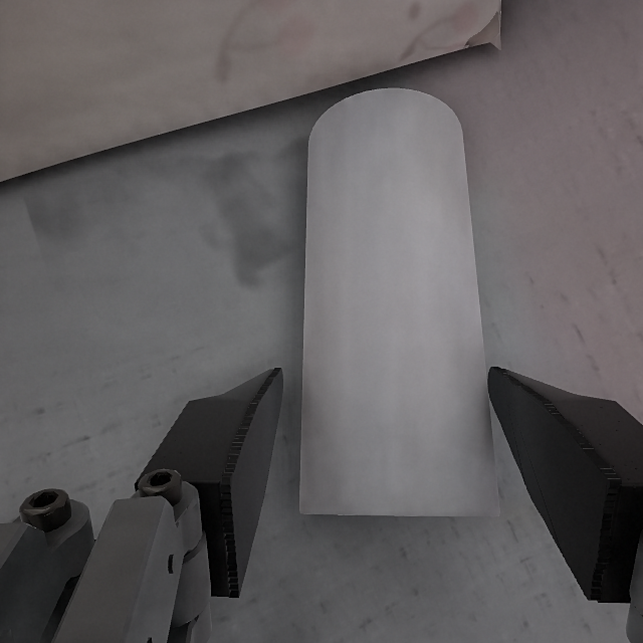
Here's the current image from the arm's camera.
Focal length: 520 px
The estimated depth of the spot at pixel (322, 276) from the camera is 0.121m.
Out of the white paper tube @ (366, 449) and the spot at pixel (213, 116), the one further from the camera is the spot at pixel (213, 116).
Relative to the camera, the spot at pixel (212, 539) sits at a depth of 0.074m.
Going straight from the spot at pixel (212, 539) to the white paper tube @ (366, 449) covers 0.036m.
A straight line from the spot at pixel (253, 490) to the spot at pixel (322, 276) would be 0.052m long.
Between the spot at pixel (457, 300) and the spot at pixel (253, 490), the one more in the foreground is the spot at pixel (253, 490).
